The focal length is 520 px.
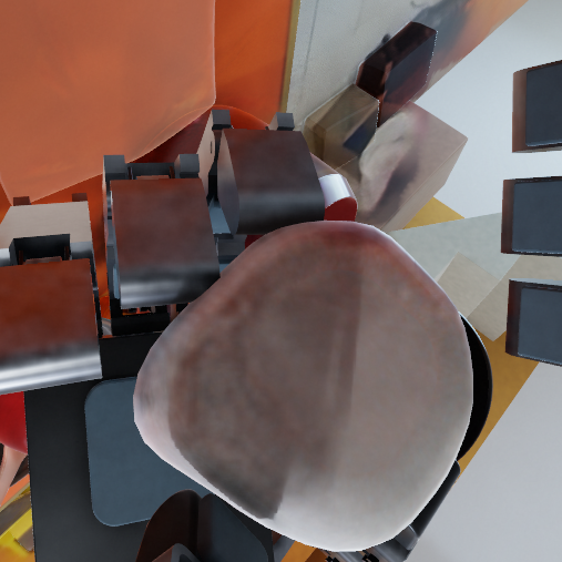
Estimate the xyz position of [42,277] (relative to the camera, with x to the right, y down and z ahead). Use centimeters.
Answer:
(-6.1, -0.1, 13.0)

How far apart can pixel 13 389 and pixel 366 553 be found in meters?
0.13

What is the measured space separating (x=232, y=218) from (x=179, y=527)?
0.252 ft

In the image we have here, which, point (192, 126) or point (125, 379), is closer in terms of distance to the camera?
point (125, 379)

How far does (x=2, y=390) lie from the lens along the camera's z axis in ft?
0.39

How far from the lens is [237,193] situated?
13.7 cm

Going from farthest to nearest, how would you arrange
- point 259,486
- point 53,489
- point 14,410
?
point 14,410, point 53,489, point 259,486

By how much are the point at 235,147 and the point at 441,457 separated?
0.10 metres

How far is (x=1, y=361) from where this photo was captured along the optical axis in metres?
0.12

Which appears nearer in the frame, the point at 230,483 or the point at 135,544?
the point at 230,483

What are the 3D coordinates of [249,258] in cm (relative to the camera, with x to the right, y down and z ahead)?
(-0.8, -0.6, 13.0)

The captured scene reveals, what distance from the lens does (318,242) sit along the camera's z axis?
0.13 m

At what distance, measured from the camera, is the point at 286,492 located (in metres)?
0.12

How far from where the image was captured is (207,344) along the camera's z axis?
0.12 m

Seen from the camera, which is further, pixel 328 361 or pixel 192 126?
pixel 192 126

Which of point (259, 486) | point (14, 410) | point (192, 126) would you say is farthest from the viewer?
point (192, 126)

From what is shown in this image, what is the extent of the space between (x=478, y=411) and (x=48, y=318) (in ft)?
2.13

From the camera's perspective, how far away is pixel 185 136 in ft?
1.75

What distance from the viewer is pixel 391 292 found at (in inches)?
5.15

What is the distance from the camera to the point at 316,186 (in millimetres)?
145

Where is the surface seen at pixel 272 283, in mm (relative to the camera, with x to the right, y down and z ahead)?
(-2, 0, 125)

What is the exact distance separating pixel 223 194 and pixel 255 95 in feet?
1.79
